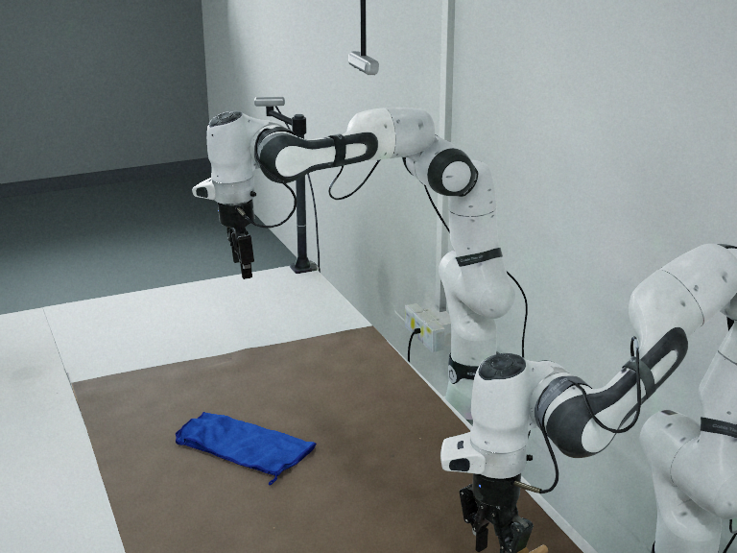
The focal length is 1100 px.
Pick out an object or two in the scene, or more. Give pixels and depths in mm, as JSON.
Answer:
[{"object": "blue towel", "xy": [274, 448], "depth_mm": 2374}]

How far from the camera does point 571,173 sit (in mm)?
2966

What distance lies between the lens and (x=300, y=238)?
3253 millimetres

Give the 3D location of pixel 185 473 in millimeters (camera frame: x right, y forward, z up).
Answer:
(-385, 2310, -415)

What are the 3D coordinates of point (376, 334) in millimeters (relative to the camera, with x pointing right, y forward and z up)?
(22, 2904, -154)

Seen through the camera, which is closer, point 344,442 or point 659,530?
point 659,530

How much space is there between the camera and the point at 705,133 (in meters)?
2.437

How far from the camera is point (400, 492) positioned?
2246 mm

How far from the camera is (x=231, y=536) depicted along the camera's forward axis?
2.114m

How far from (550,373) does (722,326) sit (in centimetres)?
98.4

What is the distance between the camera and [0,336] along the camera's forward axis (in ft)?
9.544

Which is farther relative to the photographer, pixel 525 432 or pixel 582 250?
pixel 582 250

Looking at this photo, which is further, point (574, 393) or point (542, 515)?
point (542, 515)

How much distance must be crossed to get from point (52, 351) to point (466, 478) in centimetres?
117.5

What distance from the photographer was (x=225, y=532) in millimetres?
2125

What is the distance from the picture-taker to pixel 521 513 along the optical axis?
217.8 centimetres

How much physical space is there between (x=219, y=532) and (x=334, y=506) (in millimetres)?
236

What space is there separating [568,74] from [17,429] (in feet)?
5.388
